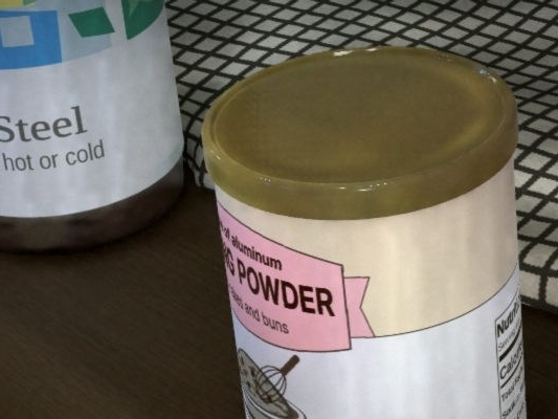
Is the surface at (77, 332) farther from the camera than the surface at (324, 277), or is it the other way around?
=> the surface at (77, 332)
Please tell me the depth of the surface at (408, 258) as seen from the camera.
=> 40.6 cm
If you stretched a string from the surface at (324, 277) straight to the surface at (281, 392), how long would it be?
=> 3.6 cm
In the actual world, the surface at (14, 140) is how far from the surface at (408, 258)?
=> 19.6 cm
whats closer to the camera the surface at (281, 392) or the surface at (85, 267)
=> the surface at (281, 392)
